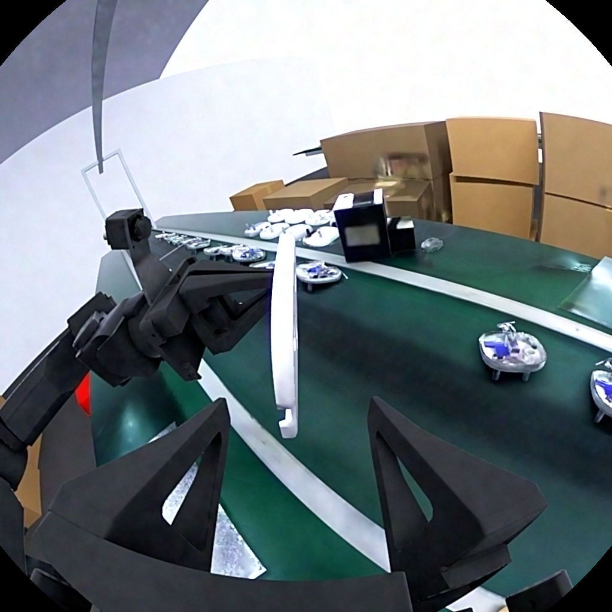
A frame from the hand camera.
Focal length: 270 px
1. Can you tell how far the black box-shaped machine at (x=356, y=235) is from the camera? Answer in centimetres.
~60.0 centimeters
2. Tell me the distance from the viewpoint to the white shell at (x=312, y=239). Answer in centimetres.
~80.9 centimeters
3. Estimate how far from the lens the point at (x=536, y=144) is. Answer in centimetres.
~78.8 centimeters
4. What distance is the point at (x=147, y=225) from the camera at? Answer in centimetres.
~16.5 centimeters
